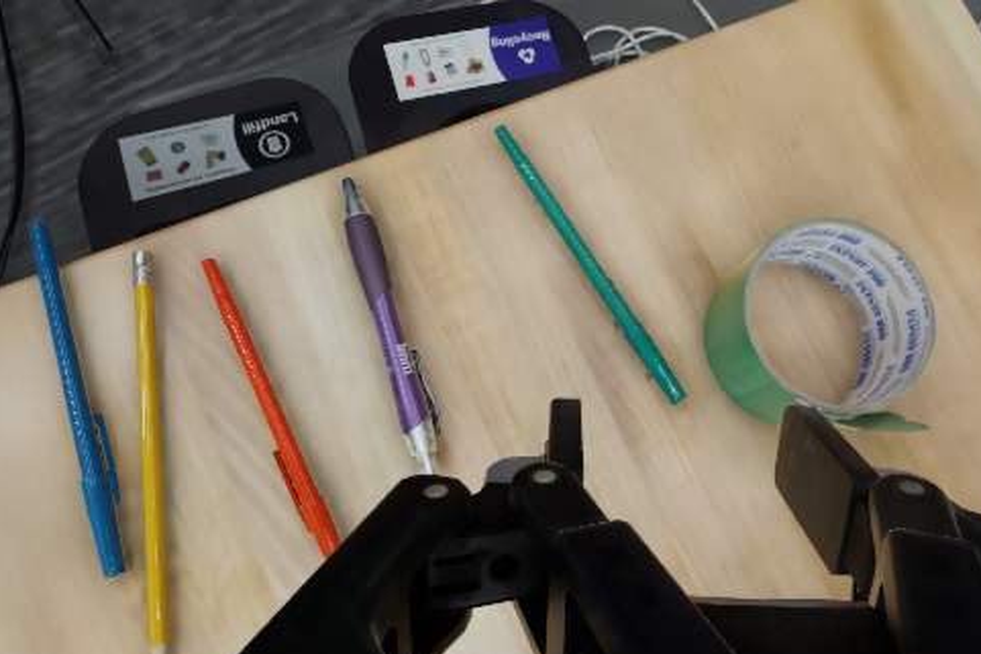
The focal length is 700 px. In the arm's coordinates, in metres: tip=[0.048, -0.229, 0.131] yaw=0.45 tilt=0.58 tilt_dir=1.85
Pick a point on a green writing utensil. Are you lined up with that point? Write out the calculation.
Green writing utensil: pixel (616, 308)
Going straight down, the gripper lands at: (583, 466)
Offset right in the image: about 0.013 m
Offset up in the image: about 0.070 m
Image right, in the arm's axes = (cos(yaw), sin(yaw)) = (cos(0.45), sin(0.45)) = (0.900, 0.435)
Image up, in the arm's axes = (-sin(yaw), cos(yaw)) = (-0.435, 0.900)
Move = offset right * image right + offset up * image up = 0.013 * (0.900, 0.435) + 0.070 * (-0.435, 0.900) = (-0.019, 0.069) m
New position = tip + move = (0.048, -0.229) + (-0.019, 0.069) = (0.029, -0.160) m
Distance to move = sqrt((-0.019)^2 + 0.069^2) = 0.072 m
Lined up (within 0.02 m)? 0.072 >= 0.02, so no
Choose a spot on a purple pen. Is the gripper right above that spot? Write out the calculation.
Purple pen: pixel (386, 320)
Going straight down, the gripper lands at: (583, 466)
Offset right in the image: about -0.088 m
Offset up in the image: about 0.057 m
Image right, in the arm's axes = (cos(yaw), sin(yaw)) = (cos(0.45), sin(0.45)) = (0.900, 0.435)
Image up, in the arm's axes = (-sin(yaw), cos(yaw)) = (-0.435, 0.900)
Move = offset right * image right + offset up * image up = -0.088 * (0.900, 0.435) + 0.057 * (-0.435, 0.900) = (-0.104, 0.013) m
New position = tip + move = (0.048, -0.229) + (-0.104, 0.013) = (-0.056, -0.216) m
Distance to move = sqrt((-0.104)^2 + 0.013^2) = 0.105 m
Lined up (within 0.02 m)? 0.105 >= 0.02, so no
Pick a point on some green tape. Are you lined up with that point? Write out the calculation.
Green tape: pixel (898, 341)
Going straight down, the gripper lands at: (583, 466)
Offset right in the image: about 0.135 m
Offset up in the image: about 0.058 m
Image right, in the arm's axes = (cos(yaw), sin(yaw)) = (cos(0.45), sin(0.45)) = (0.900, 0.435)
Image up, in the arm's axes = (-sin(yaw), cos(yaw)) = (-0.435, 0.900)
Move = offset right * image right + offset up * image up = 0.135 * (0.900, 0.435) + 0.058 * (-0.435, 0.900) = (0.096, 0.111) m
New position = tip + move = (0.048, -0.229) + (0.096, 0.111) = (0.144, -0.118) m
Distance to move = sqrt(0.096^2 + 0.111^2) = 0.147 m
Lined up (within 0.02 m)? 0.147 >= 0.02, so no
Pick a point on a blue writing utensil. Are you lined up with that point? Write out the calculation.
Blue writing utensil: pixel (90, 463)
Going straight down, the gripper lands at: (583, 466)
Offset right in the image: about -0.198 m
Offset up in the image: about -0.008 m
Image right, in the arm's axes = (cos(yaw), sin(yaw)) = (cos(0.45), sin(0.45)) = (0.900, 0.435)
Image up, in the arm's axes = (-sin(yaw), cos(yaw)) = (-0.435, 0.900)
Move = offset right * image right + offset up * image up = -0.198 * (0.900, 0.435) + (-0.008) * (-0.435, 0.900) = (-0.175, -0.093) m
New position = tip + move = (0.048, -0.229) + (-0.175, -0.093) = (-0.127, -0.322) m
Distance to move = sqrt((-0.175)^2 + (-0.093)^2) = 0.198 m
Lined up (within 0.02 m)? 0.198 >= 0.02, so no
